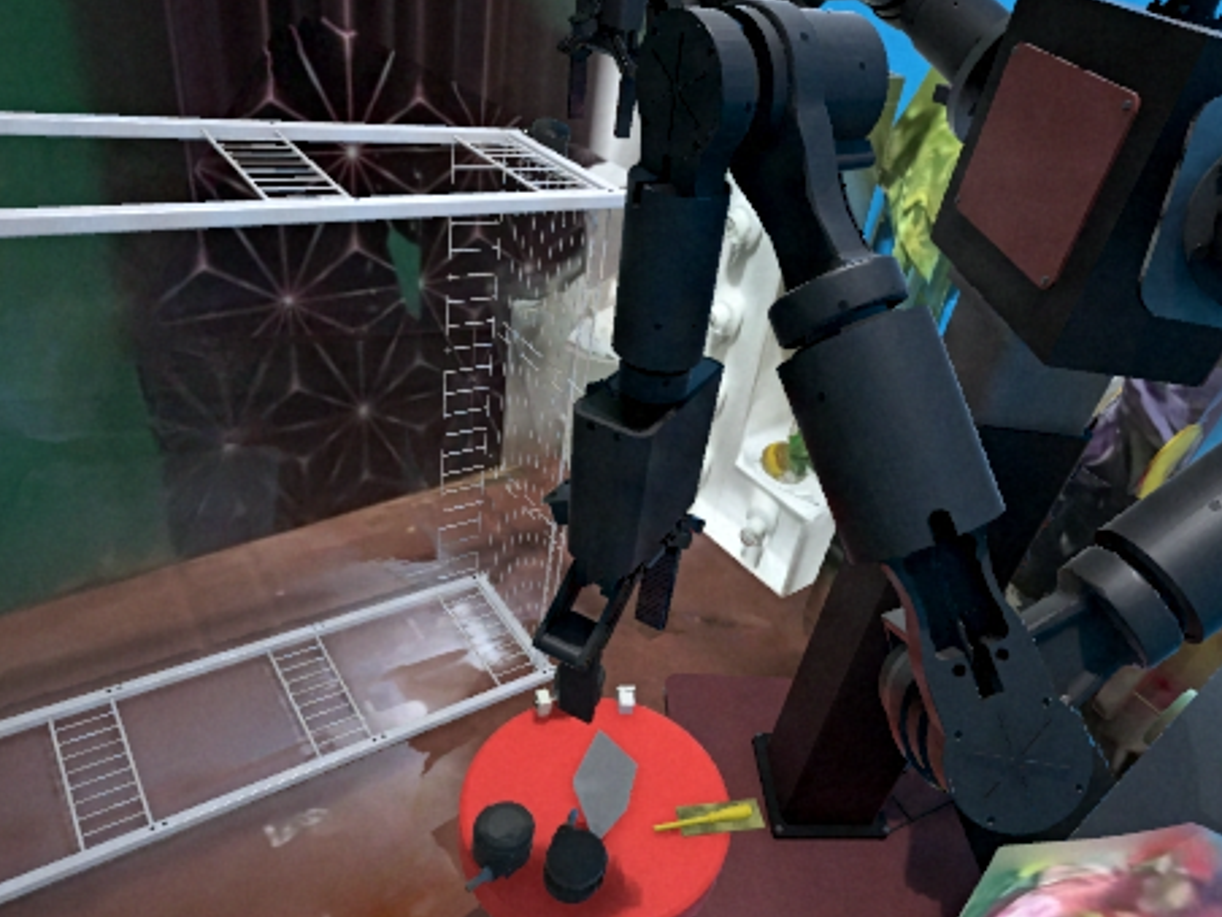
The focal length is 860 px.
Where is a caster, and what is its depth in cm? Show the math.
Position in the image: (512, 842)
Opposite edges: (497, 878), (507, 800)
Size in pixels = √((507 - 497)² + (878 - 800)²) = 79 px
True size ≈ 6.3 cm
Depth = focal length × true size / size in pixels = 860 × 6.3 / 79 = 68.6 cm
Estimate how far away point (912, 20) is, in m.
1.036
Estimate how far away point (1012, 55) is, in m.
0.853
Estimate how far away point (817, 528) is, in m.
1.736
